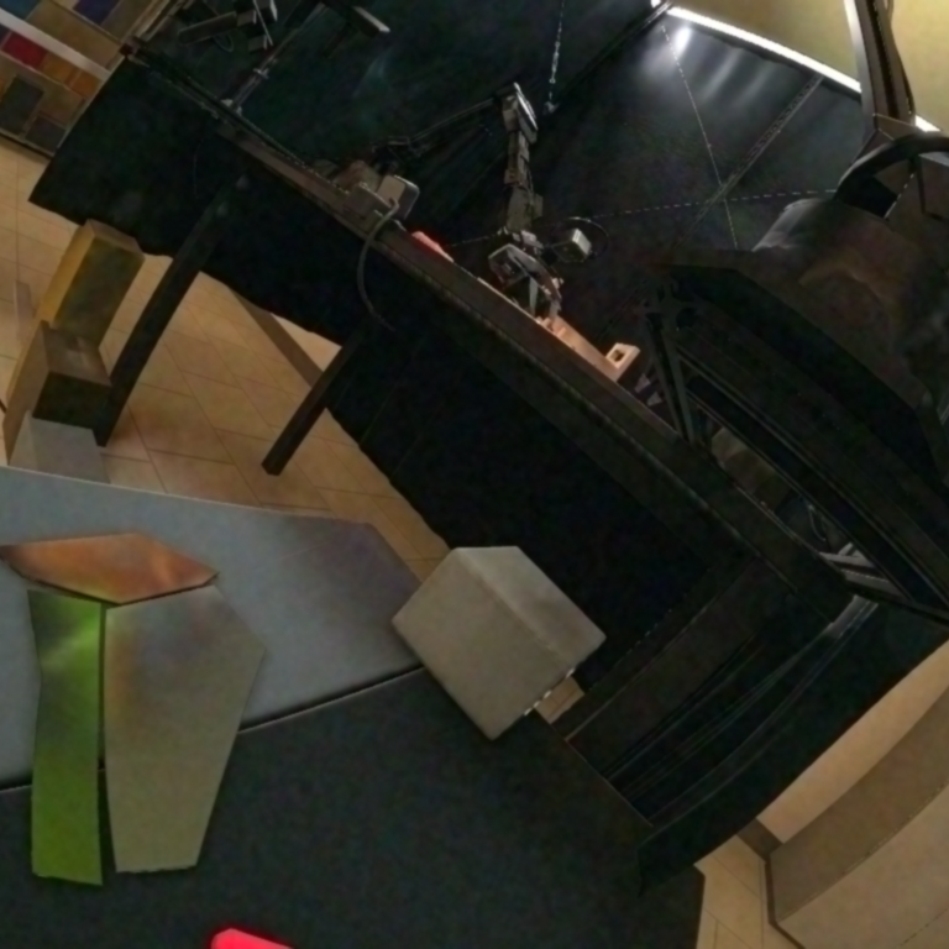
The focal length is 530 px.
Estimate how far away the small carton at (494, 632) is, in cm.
37.9
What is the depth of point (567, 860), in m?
0.284
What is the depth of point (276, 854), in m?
0.174
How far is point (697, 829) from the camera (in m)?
0.301
